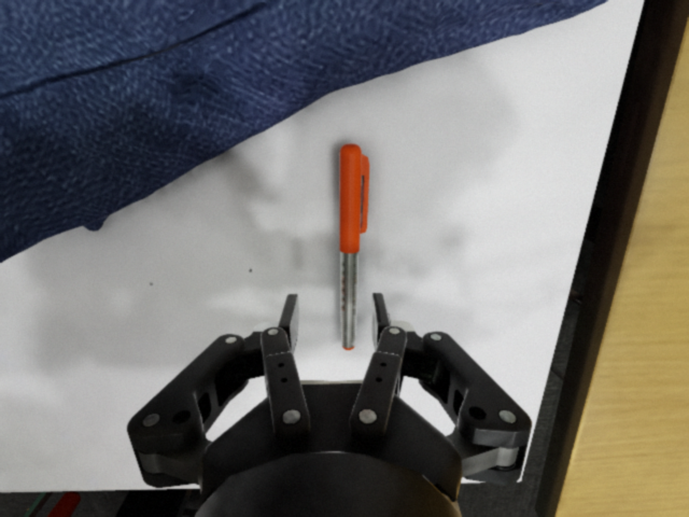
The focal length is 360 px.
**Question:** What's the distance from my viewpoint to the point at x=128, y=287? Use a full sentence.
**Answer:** The point at x=128, y=287 sits 242 mm from the camera.

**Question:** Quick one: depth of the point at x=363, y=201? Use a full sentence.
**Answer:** Measured from the camera, the point at x=363, y=201 is 210 mm away.

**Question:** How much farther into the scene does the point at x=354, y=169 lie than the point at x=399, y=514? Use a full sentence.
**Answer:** Relative to the point at x=399, y=514, the point at x=354, y=169 is further back by 122 mm.

